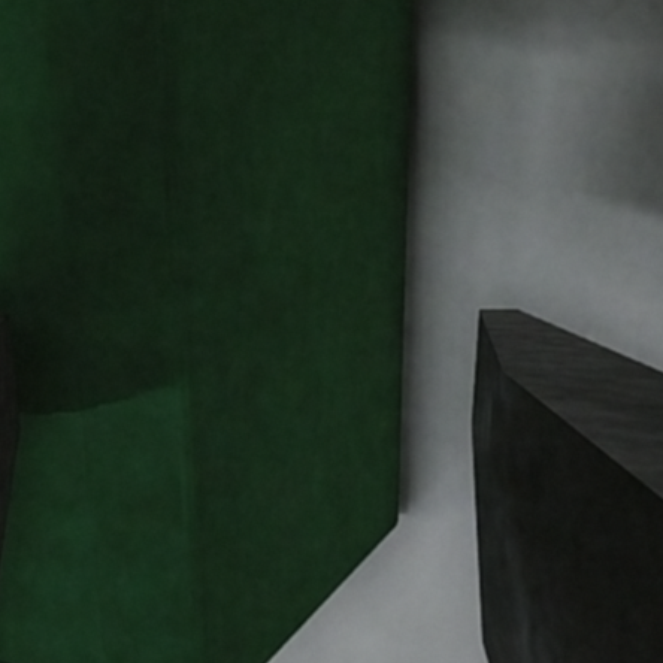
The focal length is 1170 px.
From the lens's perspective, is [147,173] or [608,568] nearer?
[608,568]

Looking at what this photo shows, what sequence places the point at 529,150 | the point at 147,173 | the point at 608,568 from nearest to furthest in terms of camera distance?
the point at 608,568
the point at 147,173
the point at 529,150

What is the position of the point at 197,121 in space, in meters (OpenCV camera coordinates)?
(-0.008, -0.013, 0.070)

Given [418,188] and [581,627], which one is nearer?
[581,627]

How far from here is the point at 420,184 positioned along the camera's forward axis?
98 millimetres

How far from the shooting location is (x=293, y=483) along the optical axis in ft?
0.297

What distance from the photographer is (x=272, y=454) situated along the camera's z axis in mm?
87

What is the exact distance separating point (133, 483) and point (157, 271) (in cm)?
1.5

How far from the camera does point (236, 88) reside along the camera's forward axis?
0.237 ft

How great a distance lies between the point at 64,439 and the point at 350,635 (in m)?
0.055

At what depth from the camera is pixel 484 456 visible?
0.067 m

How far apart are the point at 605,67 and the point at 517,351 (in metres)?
0.032

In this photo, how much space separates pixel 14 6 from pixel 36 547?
0.122 feet

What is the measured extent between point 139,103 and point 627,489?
3.7 centimetres

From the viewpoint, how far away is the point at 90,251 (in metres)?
0.071

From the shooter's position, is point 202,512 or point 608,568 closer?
point 608,568

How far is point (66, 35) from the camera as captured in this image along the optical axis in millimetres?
65

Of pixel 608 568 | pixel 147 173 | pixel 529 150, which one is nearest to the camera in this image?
pixel 608 568

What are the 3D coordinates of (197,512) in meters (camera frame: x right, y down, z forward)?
(-0.009, 0.012, 0.079)

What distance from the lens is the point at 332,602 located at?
123 mm

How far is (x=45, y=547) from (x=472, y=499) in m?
0.041

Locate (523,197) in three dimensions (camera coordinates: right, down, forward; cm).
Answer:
(1.5, -1.1, 9.2)

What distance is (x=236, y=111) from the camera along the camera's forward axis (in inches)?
2.87
